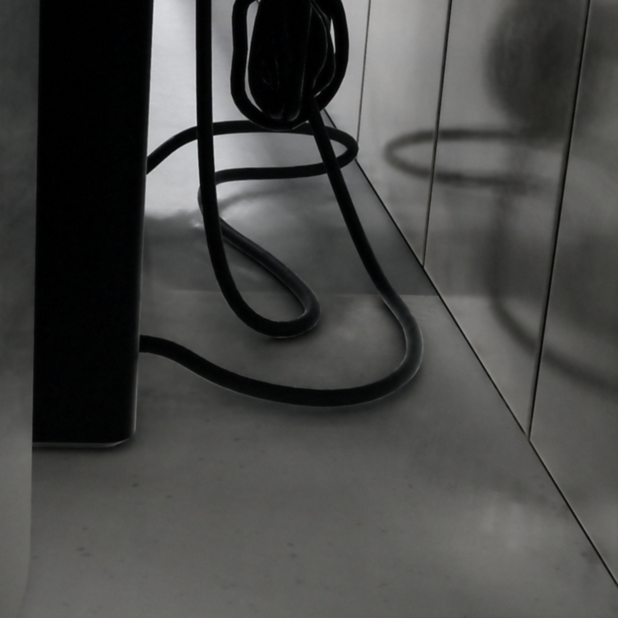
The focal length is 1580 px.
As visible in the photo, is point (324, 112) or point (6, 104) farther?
point (324, 112)

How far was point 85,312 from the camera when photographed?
576 mm

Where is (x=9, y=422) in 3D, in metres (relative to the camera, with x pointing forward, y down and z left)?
(0.420, 0.030, 0.080)

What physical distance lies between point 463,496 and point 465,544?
0.04m

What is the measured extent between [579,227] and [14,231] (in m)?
0.24

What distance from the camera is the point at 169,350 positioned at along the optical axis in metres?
0.64

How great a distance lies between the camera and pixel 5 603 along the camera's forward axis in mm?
436

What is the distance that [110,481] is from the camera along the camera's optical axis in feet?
1.89

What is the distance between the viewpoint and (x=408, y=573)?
53.0cm

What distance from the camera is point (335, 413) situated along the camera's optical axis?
0.65 m

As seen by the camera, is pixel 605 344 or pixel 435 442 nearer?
pixel 605 344

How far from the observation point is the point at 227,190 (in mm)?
932

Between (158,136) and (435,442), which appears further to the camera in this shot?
(158,136)

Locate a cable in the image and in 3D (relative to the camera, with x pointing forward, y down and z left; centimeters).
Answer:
(278, 61), at (78.8, -12.3, 1.5)

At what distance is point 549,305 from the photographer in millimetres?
607

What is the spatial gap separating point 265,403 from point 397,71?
302mm

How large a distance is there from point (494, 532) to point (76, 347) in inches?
6.53

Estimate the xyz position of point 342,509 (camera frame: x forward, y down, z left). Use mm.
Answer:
(569, 72, -12)
